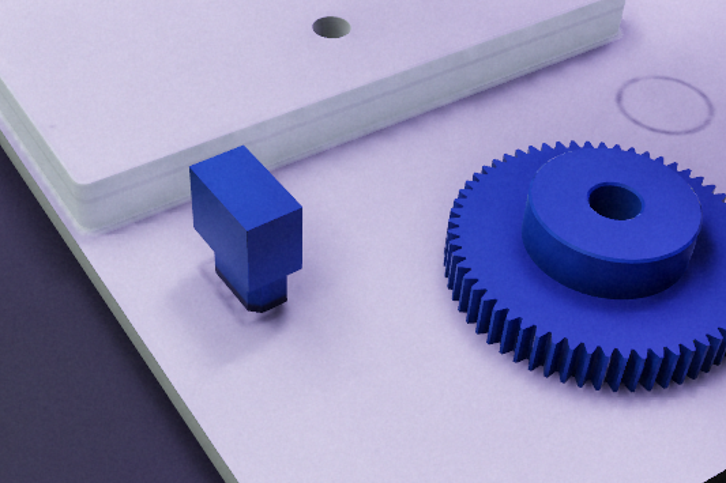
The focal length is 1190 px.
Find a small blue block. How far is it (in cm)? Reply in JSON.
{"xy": [249, 229], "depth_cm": 21.4}
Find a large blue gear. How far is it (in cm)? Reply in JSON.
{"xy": [647, 305], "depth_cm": 22.6}
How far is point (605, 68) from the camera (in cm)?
29.6
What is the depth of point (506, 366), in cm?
22.7
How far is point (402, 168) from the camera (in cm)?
26.7
